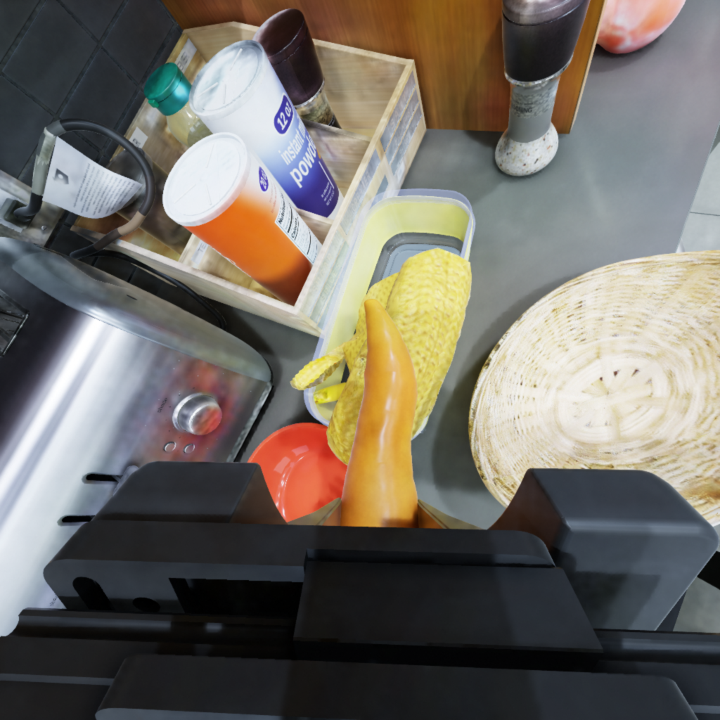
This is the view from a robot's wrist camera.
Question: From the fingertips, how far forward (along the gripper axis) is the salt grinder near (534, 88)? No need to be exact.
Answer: 25 cm

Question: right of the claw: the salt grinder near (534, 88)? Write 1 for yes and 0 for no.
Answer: 1

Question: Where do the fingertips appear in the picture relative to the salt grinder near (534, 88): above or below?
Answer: below

